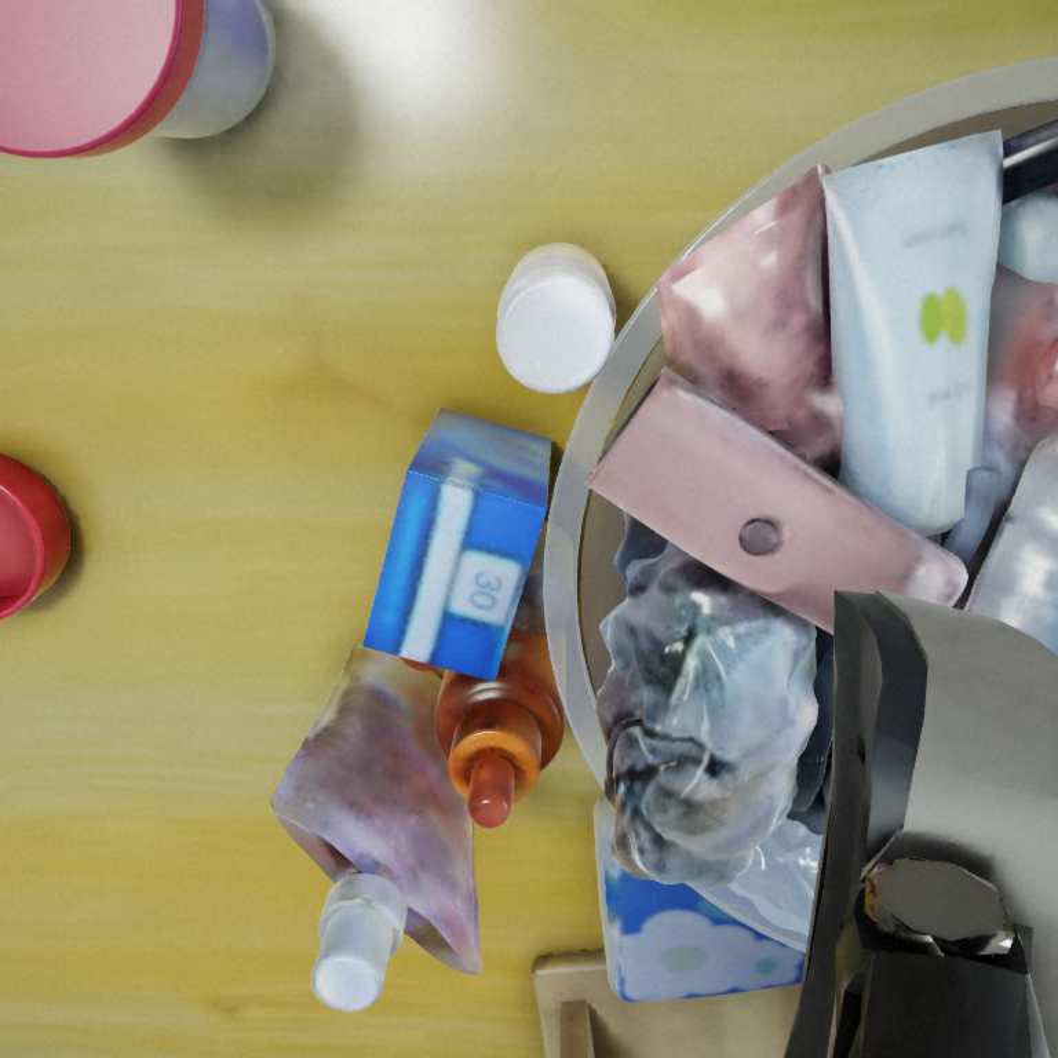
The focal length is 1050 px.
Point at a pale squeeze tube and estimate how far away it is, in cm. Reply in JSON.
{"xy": [897, 354], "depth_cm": 23.4}
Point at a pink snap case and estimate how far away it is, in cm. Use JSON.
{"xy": [784, 547], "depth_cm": 23.6}
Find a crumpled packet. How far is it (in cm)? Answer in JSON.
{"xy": [700, 708], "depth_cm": 24.6}
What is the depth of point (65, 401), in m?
0.331
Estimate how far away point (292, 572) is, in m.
0.347
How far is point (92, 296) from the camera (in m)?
0.320
